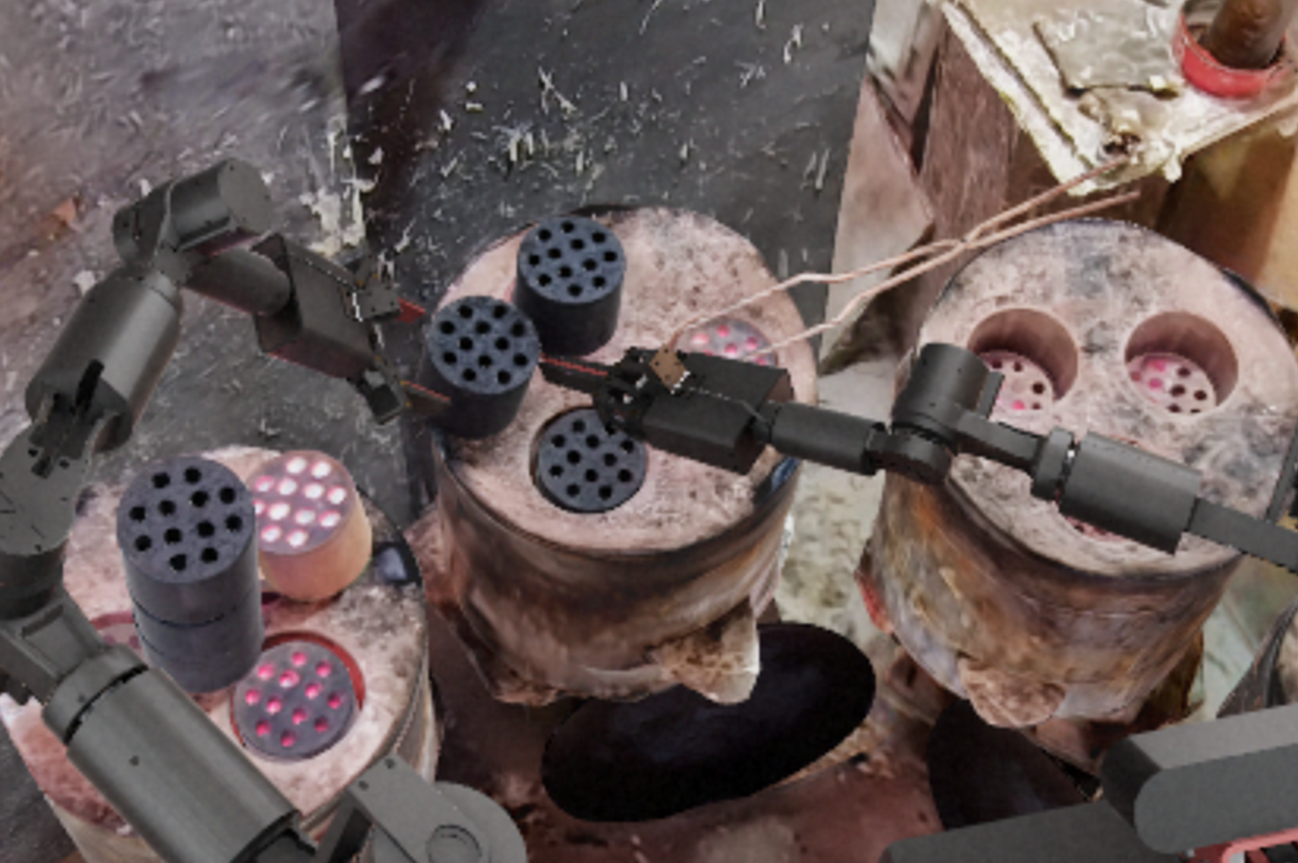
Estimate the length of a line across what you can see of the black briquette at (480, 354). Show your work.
Actual size: about 13.0 cm
Edge pixels: (457, 437), (496, 299)
Size in the image = sqrt((496 - 457)^2 + (437 - 299)^2) = 143 px
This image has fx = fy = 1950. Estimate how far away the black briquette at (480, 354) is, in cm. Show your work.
Depth = focal length * actual size / size in the image = 1950 * 13.0 / 143 = 177.3 cm
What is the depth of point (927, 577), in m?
1.942
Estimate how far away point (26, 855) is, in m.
2.317
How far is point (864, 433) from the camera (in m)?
1.564
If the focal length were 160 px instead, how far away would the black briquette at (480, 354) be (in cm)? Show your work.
Depth = focal length * actual size / size in the image = 160 * 13.0 / 143 = 14.5 cm
